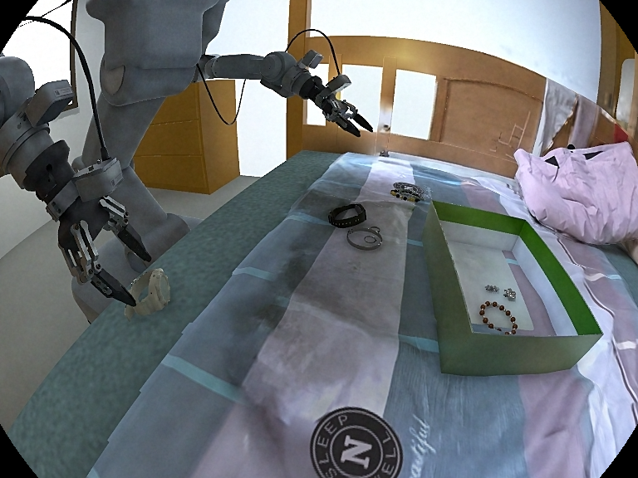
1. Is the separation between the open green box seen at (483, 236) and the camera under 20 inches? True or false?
True
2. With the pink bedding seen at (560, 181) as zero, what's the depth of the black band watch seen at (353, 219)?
-3.1 inches
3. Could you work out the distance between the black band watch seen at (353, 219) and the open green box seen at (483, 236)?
9.7 inches
